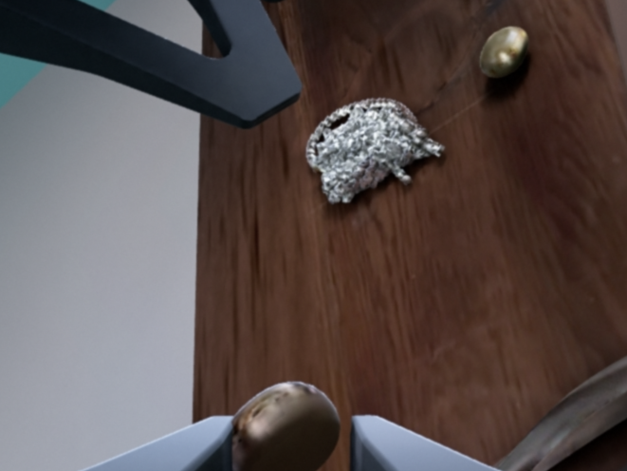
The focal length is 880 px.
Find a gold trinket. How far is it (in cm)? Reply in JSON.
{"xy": [505, 42], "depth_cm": 22.5}
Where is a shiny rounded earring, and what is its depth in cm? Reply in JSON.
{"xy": [279, 415], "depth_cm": 7.8}
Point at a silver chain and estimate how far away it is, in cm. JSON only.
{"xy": [381, 149], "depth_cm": 24.2}
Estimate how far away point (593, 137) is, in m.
0.202
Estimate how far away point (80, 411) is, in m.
1.686
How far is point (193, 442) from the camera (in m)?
0.066
